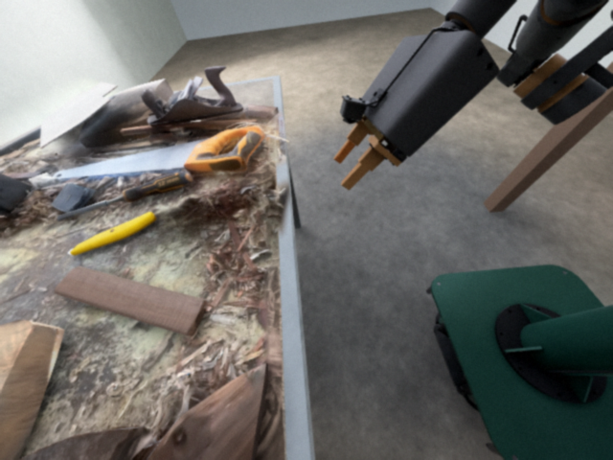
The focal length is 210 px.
Prompt: The wood shavings located at (230, 362) and the brown wood strip located at (141, 302): which of them is farther from the lens?
Response: the brown wood strip

Prompt: need distance the hand plane located at (192, 105) to the yellow utility knife located at (147, 219)
Response: roughly 32.3cm

Prompt: Does the camera see the yellow utility knife located at (147, 219) at a greater distance than the hand plane located at (192, 105)? True or false?
Response: false

Prompt: At what distance from the camera does the hand saw located at (194, 150) appear?
Response: roughly 47.1cm

Prompt: From where this photo was taken, how far away is pixel (104, 215)?
Response: roughly 42.8cm

Prompt: Nearer to camera: pixel (58, 393), or pixel (176, 425)?
Response: pixel (176, 425)

Prompt: How far from the camera would you say pixel (431, 91) is?
Response: roughly 17.5cm

Prompt: Hey, which is nearer the camera, pixel (403, 70) or pixel (216, 149)?
Response: pixel (403, 70)

